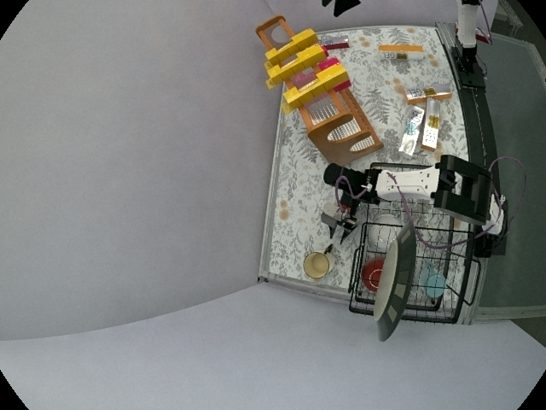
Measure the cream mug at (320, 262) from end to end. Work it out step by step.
True span ≈ 10.1 cm
Endpoints: (304, 270), (333, 257)
Span in pixels = √((333 - 304)² + (270 - 257)²) = 32 px
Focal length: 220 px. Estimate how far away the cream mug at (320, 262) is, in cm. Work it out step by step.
Depth = focal length × true span / span in pixels = 220 × 10.1 / 32 = 69.4 cm
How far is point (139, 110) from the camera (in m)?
0.358
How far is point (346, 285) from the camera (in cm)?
66.8
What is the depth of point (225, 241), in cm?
64.9
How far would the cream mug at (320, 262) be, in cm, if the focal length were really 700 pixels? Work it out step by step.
Depth = focal length × true span / span in pixels = 700 × 10.1 / 32 = 220.9 cm
